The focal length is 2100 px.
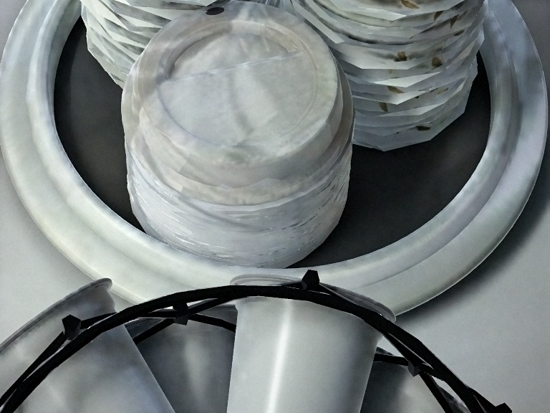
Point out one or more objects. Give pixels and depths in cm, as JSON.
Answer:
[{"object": "coffee pod rack", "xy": [33, 378], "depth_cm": 56.5}]

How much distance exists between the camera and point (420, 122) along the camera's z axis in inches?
35.73

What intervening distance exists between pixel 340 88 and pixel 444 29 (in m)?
0.050

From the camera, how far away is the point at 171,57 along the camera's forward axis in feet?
2.801

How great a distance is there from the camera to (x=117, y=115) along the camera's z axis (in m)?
0.923

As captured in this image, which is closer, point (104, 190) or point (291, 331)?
point (291, 331)

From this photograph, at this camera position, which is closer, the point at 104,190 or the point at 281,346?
the point at 281,346

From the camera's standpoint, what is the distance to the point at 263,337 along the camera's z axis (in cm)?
59.4

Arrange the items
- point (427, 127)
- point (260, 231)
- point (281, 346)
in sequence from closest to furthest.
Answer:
point (281, 346) → point (260, 231) → point (427, 127)

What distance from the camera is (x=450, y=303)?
2.926 feet

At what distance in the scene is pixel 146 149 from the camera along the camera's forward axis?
844 millimetres

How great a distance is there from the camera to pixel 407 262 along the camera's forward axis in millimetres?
877

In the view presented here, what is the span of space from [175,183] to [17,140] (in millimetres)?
103

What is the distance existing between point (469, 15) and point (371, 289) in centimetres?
12.0

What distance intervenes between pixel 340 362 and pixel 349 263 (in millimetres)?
277

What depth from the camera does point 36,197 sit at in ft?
2.935

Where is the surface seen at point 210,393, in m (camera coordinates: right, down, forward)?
(-0.019, 0.055, 0.619)

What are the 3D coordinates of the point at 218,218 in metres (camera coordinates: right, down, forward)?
(-0.023, 0.005, 0.843)
